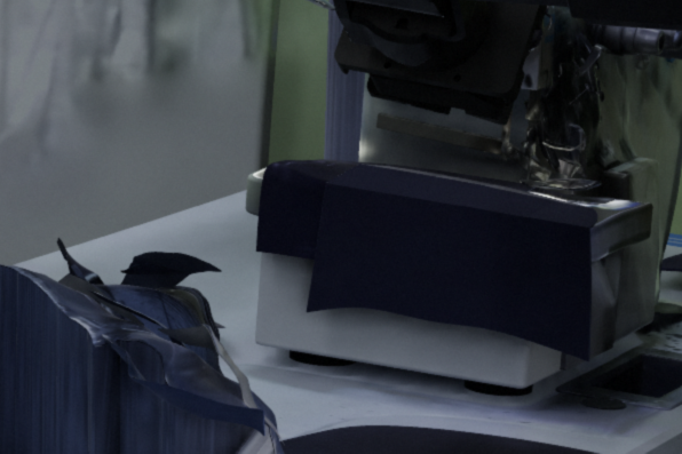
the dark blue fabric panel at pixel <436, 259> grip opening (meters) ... 0.09
